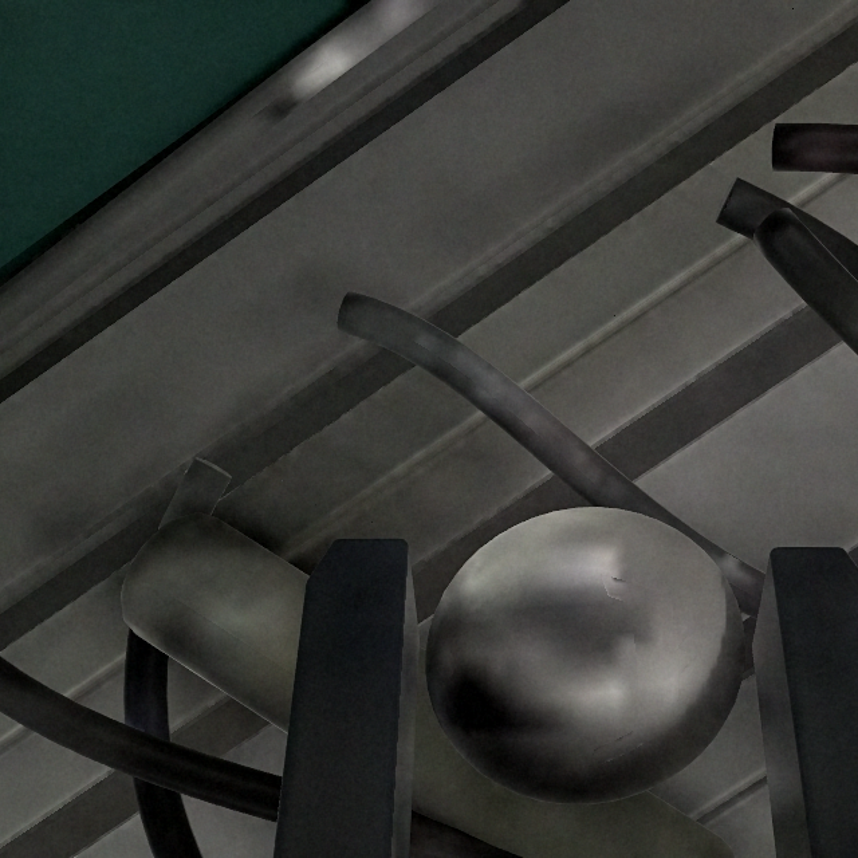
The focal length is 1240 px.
- I need the width of the shiny grey ball. Report lengths in m. Roughly is fine. Return JSON.
- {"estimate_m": 0.03}
- What's the range from the camera to the shiny grey ball in m? Roughly is fine. Return JSON.
- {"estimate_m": 0.11}
